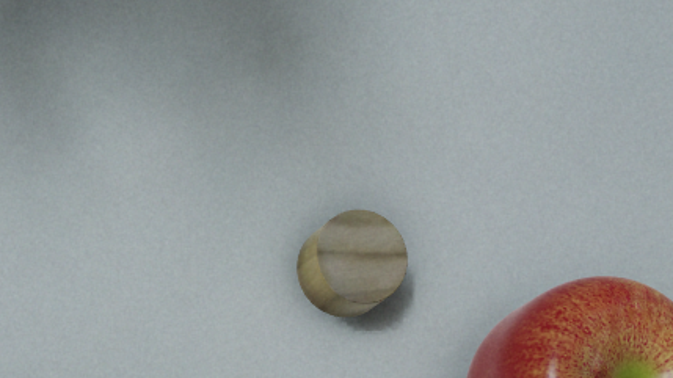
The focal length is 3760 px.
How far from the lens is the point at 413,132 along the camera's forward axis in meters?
1.256

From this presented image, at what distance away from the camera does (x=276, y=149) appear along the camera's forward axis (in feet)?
4.066

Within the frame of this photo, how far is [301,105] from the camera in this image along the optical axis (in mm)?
1246

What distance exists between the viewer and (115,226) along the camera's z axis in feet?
3.987

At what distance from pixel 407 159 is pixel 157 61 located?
0.090m

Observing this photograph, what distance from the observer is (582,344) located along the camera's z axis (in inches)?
46.34

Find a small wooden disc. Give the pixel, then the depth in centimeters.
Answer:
(349, 275), 121.3 centimeters

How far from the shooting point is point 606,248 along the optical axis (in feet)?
4.157

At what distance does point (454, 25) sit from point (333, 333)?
0.117 meters

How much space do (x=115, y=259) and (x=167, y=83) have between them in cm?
6.3

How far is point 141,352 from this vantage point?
1208mm

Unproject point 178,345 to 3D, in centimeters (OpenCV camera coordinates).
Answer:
(-5.1, 5.0, 121.2)

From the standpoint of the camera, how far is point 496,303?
1250 millimetres

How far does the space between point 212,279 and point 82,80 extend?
0.254ft

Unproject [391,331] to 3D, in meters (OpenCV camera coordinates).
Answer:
(0.018, 0.047, 1.236)
